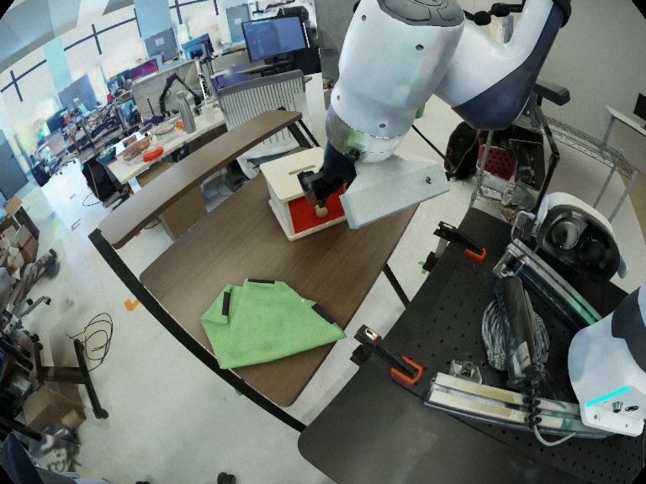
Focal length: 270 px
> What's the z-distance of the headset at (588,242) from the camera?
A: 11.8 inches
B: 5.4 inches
A: 11.8 inches
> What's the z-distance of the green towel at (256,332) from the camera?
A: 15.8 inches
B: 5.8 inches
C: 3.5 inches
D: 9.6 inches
A: 15.8 inches
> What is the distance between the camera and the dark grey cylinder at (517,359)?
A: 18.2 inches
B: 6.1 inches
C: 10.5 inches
C: 10.5 inches
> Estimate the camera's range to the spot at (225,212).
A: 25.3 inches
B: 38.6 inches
A: 25.3 inches
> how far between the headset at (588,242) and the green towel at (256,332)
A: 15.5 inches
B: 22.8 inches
B: 22.8 inches
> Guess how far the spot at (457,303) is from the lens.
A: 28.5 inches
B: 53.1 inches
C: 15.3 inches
C: 15.3 inches
